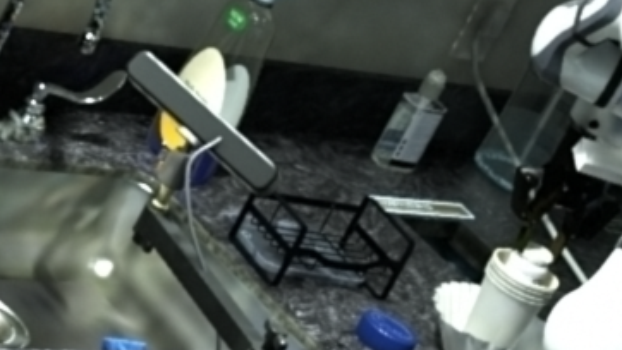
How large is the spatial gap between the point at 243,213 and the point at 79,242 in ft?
0.72

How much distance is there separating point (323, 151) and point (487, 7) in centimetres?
32.7

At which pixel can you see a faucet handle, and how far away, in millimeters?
(117,78), 3748 millimeters

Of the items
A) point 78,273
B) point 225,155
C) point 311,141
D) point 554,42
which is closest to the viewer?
point 225,155

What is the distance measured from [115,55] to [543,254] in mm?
592

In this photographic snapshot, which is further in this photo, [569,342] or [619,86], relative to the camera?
[619,86]

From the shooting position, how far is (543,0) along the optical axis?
14.312 feet

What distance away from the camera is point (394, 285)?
3.87m

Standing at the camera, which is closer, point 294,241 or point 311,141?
point 294,241

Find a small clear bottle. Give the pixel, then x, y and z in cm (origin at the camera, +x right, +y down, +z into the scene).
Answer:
(408, 148), at (13.1, -3.6, 419.9)

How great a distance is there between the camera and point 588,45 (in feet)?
11.34

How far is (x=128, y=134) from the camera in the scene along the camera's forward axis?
12.765 feet

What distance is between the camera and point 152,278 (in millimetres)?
3800

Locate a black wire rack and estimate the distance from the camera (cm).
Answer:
(284, 258), 368.7 cm

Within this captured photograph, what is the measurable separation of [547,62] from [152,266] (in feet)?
1.93

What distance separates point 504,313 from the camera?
3.72 metres

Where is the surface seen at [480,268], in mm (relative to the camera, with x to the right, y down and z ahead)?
(225, 124, 4144)

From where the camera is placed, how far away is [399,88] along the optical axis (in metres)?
4.25

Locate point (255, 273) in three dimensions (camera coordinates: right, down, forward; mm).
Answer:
(-66, 117, 3702)

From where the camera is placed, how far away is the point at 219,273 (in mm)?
3722
